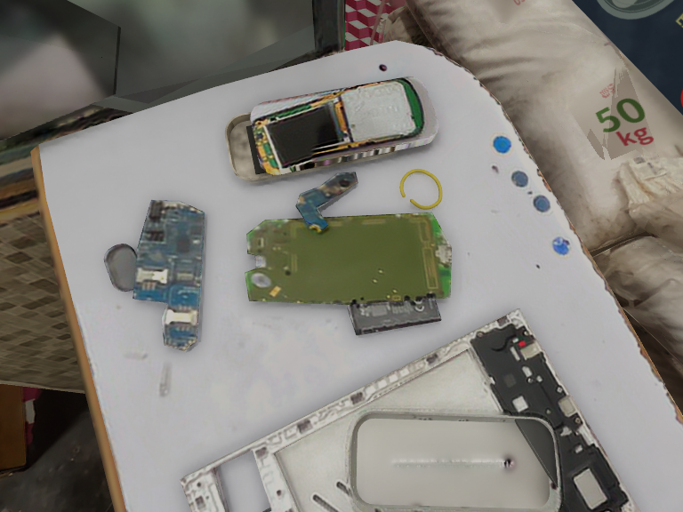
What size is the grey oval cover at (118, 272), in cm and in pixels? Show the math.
Actual size ≈ 2.9 cm
Endpoints: (117, 290), (121, 243)
Size in pixels = √((121 − 117)² + (290 − 243)²) = 47 px
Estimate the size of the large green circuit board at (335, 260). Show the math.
Actual size ≈ 12.0 cm
Endpoints: (255, 264), (451, 255)
Size in pixels = √((451 − 255)² + (264 − 255)²) = 196 px
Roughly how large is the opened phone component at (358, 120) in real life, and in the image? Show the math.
Actual size ≈ 11.9 cm
Endpoints: (254, 141), (432, 106)
Size in pixels = √((432 − 254)² + (141 − 106)²) = 181 px
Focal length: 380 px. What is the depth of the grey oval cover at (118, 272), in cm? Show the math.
Distance from the camera = focal length × actual size / size in pixels = 380 × 2.9 / 47 = 23.4 cm
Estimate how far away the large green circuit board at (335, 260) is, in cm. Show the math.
Distance from the camera = focal length × actual size / size in pixels = 380 × 12.0 / 196 = 23.3 cm
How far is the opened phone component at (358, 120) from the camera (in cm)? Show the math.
Distance from the camera = focal length × actual size / size in pixels = 380 × 11.9 / 181 = 25.0 cm
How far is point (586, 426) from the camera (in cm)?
21.0
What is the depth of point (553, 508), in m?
0.200
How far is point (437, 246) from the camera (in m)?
0.233
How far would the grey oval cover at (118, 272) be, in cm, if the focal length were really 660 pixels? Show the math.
Distance from the camera = focal length × actual size / size in pixels = 660 × 2.9 / 47 = 40.7 cm
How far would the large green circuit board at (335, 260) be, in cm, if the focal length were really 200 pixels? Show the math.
Distance from the camera = focal length × actual size / size in pixels = 200 × 12.0 / 196 = 12.2 cm
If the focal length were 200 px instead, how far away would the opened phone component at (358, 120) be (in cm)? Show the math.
Distance from the camera = focal length × actual size / size in pixels = 200 × 11.9 / 181 = 13.1 cm
